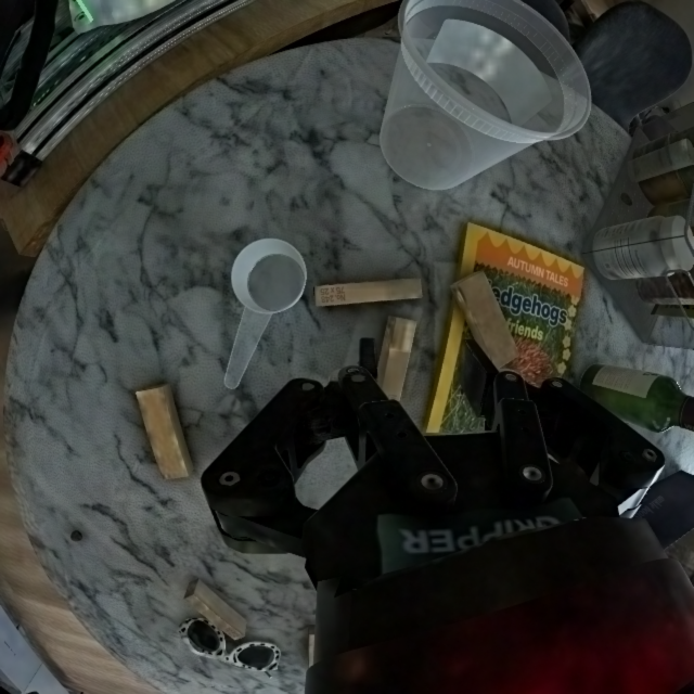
<question>In your own frame, how far and which ways do you need to move to touch the block @ <161, 421>?</question>
<answer>178 millimetres left / 76 millimetres down / 35 millimetres forward</answer>
<question>How much left-right adjustment before the fingers are lined up with the clear plastic container @ <493, 58>?</question>
<answer>67 millimetres right</answer>
<question>To get the tool pointing straight at the small translucent measuring cup @ <255, 275>, which way do I go and by how much?</question>
<answer>104 millimetres left / 19 millimetres up</answer>
<question>What left-right and up-down translation of the end effector aligns it with the wooden block @ <341, 297>, leaving depth alone?</question>
<answer>40 millimetres left / 8 millimetres up</answer>
<question>Determine whether the surface at <165, 39> is within 250 millimetres of the end-effector fingertips. (Y/N)</question>
<answer>N</answer>
<question>Teleop question: on the wrist feed, do I drive up or down to aim at the clear plastic container @ <493, 58>?</question>
<answer>up</answer>
<question>the move, not forward, that aims the claw at the surface at <229, 563>?</question>
<answer>145 millimetres left / 224 millimetres down</answer>
<question>What up/down adjustment of the end effector, in its own frame, centers it on the surface at <238, 91>?</question>
<answer>176 millimetres up</answer>
